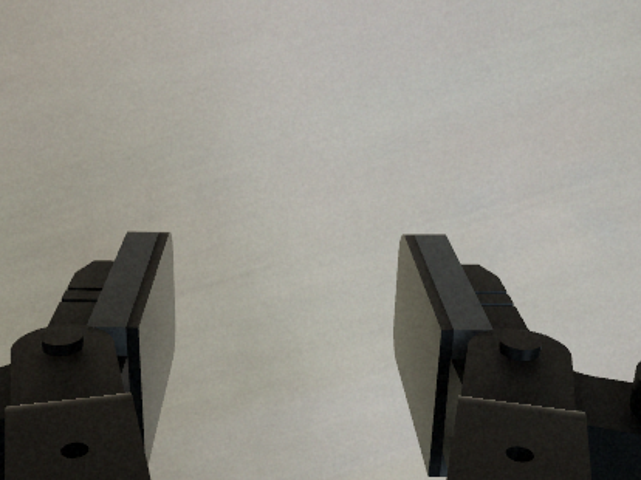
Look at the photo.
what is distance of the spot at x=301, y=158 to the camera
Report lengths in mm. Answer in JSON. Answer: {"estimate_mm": 283}
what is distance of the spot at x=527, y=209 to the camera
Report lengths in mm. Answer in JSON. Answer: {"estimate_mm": 299}
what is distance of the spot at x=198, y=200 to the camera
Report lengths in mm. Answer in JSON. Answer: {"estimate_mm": 283}
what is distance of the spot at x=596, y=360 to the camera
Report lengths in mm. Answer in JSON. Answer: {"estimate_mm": 320}
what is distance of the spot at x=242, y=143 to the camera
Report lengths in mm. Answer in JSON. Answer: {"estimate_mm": 279}
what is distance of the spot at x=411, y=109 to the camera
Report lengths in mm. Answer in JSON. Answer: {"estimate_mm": 283}
